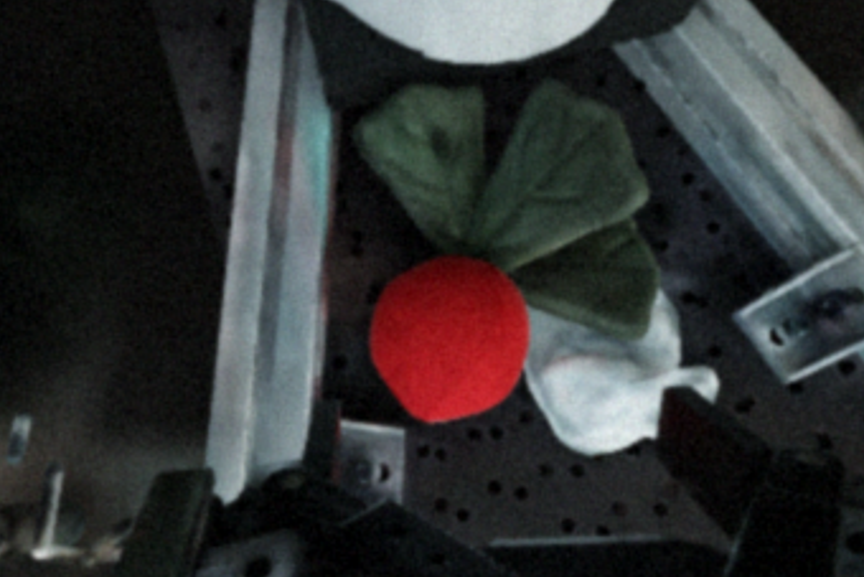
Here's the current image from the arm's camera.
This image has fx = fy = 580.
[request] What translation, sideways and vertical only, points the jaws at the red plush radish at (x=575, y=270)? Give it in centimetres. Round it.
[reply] Right by 5 cm; up by 2 cm.
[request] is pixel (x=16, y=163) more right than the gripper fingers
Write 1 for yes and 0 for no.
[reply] 0
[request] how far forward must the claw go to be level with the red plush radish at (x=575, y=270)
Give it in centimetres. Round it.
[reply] Around 9 cm.
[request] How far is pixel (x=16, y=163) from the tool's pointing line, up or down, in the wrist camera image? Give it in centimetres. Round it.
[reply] Up by 6 cm.
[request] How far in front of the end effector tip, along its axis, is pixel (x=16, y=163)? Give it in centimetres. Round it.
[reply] Around 18 cm.
